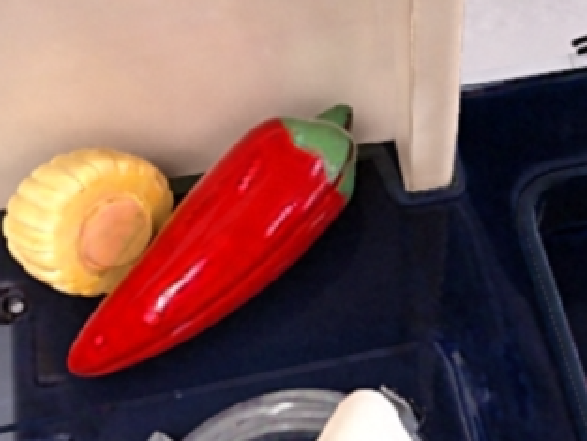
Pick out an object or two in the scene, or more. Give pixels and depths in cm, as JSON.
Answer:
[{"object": "yellow ridged toy", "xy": [60, 244], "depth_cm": 19.8}, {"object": "red chili pepper", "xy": [250, 237], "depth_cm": 19.6}]

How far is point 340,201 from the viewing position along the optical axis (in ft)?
0.677

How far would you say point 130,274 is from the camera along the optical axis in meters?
0.201

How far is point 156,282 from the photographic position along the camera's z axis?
0.644 ft

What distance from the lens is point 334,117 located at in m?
0.215
